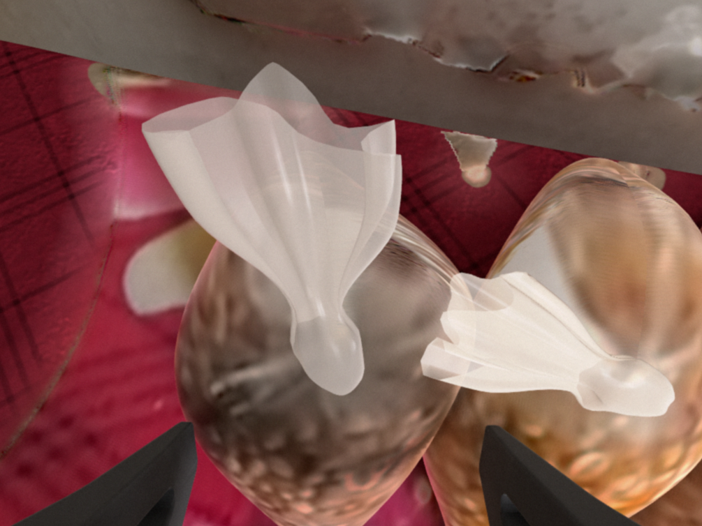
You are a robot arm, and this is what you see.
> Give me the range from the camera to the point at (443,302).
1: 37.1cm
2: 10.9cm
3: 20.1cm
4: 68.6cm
2
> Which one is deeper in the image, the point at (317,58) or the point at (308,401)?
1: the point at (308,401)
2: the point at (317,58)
2
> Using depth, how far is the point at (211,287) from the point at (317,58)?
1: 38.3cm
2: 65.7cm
1
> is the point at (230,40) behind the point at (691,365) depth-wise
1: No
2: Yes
2
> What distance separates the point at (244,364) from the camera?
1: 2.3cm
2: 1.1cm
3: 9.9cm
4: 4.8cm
3
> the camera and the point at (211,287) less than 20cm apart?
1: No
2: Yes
2
